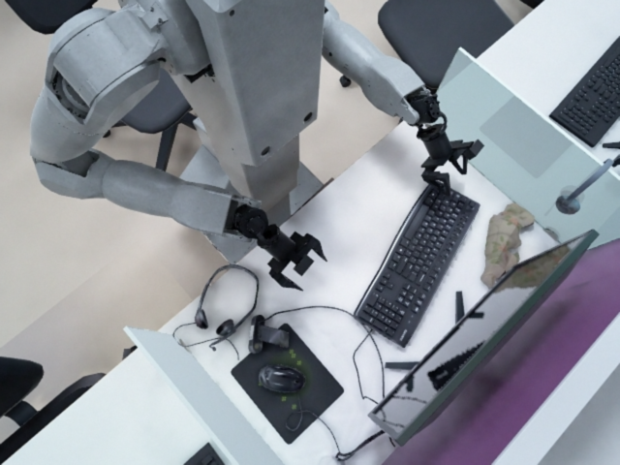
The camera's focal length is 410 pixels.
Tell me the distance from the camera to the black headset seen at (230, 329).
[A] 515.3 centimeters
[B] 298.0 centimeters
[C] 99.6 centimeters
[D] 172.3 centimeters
[C] 99.6 centimeters
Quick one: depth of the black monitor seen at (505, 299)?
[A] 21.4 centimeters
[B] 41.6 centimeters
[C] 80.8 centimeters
[C] 80.8 centimeters
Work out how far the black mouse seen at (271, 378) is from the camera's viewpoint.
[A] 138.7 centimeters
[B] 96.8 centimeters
[B] 96.8 centimeters
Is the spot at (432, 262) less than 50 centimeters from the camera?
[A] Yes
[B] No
[B] No
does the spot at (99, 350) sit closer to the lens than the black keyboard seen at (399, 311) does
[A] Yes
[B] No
[B] No
